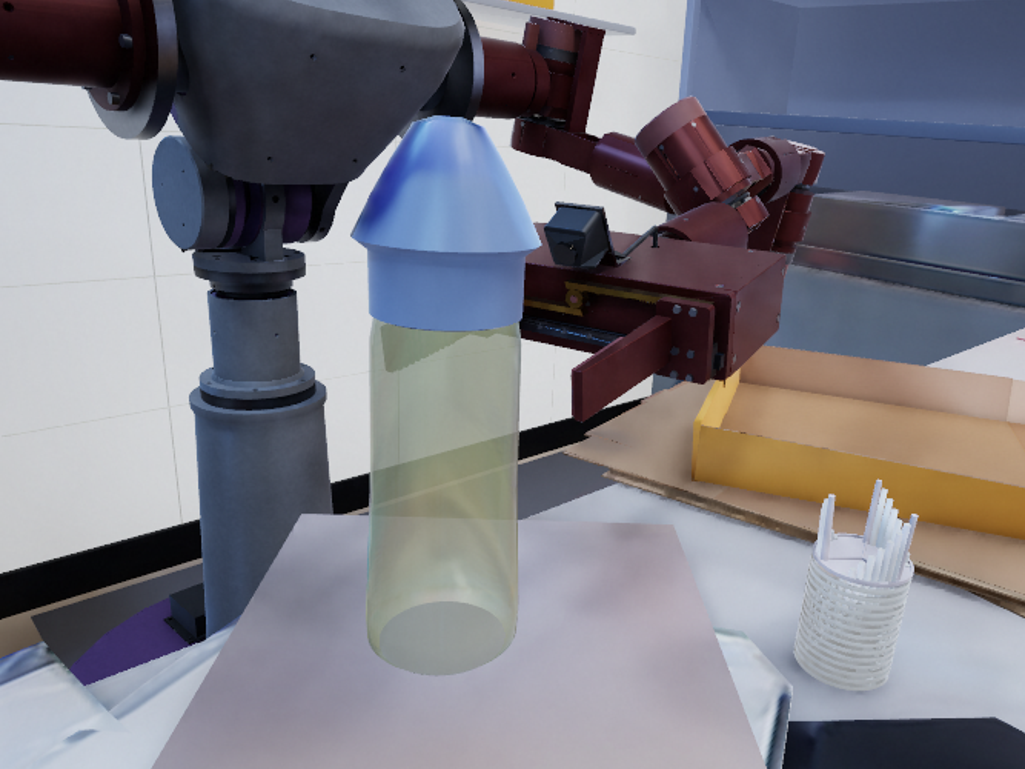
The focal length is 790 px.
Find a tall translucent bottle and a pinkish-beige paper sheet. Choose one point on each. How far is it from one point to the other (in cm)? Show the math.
Tall translucent bottle: at (415, 585), depth ~ 31.9 cm
Pinkish-beige paper sheet: at (298, 695), depth ~ 31.9 cm
Difference in the image plane ~ 6.5 cm
Depth difference = 31.9 - 31.9 = 0.0 cm
Total distance = sqrt(difference in the image plane**2 + depth difference**2) = sqrt(6.5**2 + 0.0**2) = 6.5 cm
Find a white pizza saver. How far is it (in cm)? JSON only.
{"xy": [838, 562], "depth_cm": 35.9}
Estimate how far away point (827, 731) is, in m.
0.33
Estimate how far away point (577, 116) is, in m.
1.05
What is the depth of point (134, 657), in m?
1.13
